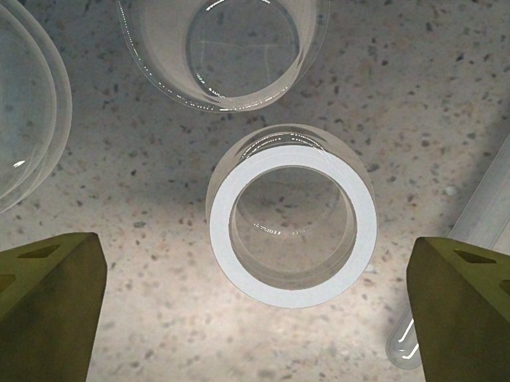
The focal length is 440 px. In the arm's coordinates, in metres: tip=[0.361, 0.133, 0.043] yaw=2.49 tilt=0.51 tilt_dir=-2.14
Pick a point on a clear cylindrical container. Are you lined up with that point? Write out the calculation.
Clear cylindrical container: at (279, 177)
Where the gripper would land: (265, 205)
Gap right in the picture ≈ 0.006 m
Gap up in the picture ≈ 0.011 m
Picture right, in the arm's axes = (cos(yaw), sin(yaw)) = (cos(2.49), sin(2.49)) = (-0.795, 0.606)
Picture up, in the arm's axes = (-sin(yaw), cos(yaw)) = (-0.606, -0.795)
Move = gap right * picture right + gap up * picture up = 0.006 * (-0.795, 0.606) + 0.011 * (-0.606, -0.795) = (-0.011, -0.005) m
Goal = tip + move = (0.361, 0.133) + (-0.011, -0.005) = (0.350, 0.128) m
Distance to move = sqrt((-0.011)^2 + (-0.005)^2) = 0.012 m
Lined up (within 0.02 m)? 0.012 < 0.02, so yes
